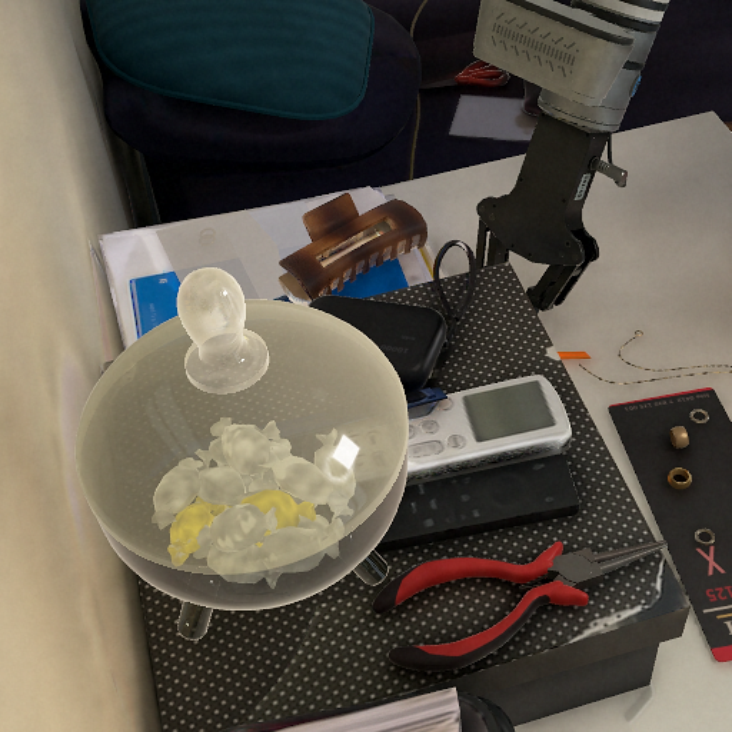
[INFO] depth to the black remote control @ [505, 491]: 578 mm.
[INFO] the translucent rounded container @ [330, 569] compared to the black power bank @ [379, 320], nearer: The translucent rounded container.
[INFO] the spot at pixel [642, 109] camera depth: 1482 mm.
